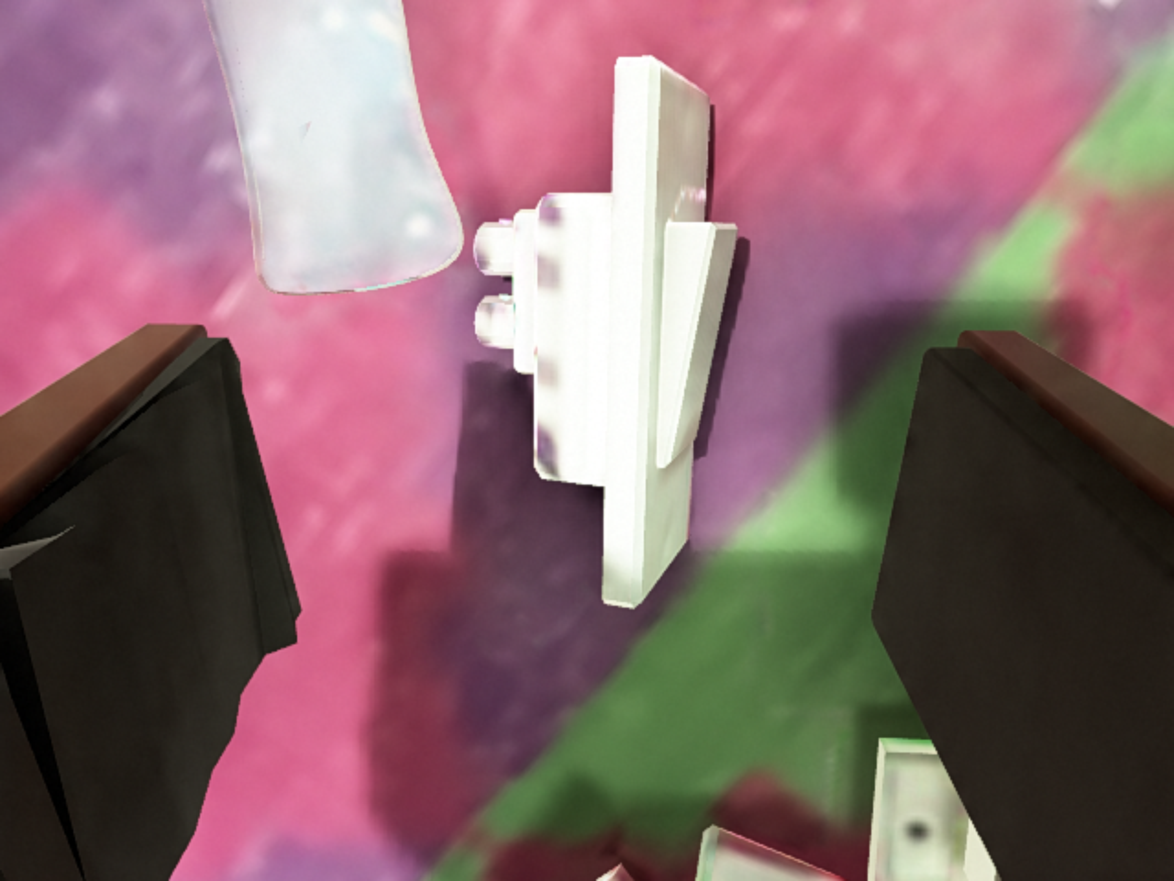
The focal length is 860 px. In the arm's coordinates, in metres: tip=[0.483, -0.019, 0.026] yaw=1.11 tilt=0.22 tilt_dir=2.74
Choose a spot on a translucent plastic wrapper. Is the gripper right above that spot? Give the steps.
Translucent plastic wrapper: at (351, 122)
Spot straight below the gripper: (582, 421)
Gap right in the picture: about -0.025 m
Gap up in the picture: about 0.031 m
Picture right, in the arm's axes = (cos(yaw), sin(yaw)) = (cos(1.11), sin(1.11)) = (0.445, 0.896)
Picture up, in the arm's axes = (-sin(yaw), cos(yaw)) = (-0.896, 0.445)
Move = gap right * picture right + gap up * picture up = -0.025 * (0.445, 0.896) + 0.031 * (-0.896, 0.445) = (-0.039, -0.009) m
New position = tip + move = (0.483, -0.019) + (-0.039, -0.009) = (0.444, -0.028) m
Length of the move = sqrt((-0.039)^2 + (-0.009)^2) = 0.040 m
Lined up (within 0.02 m)? 0.040 >= 0.02, so no
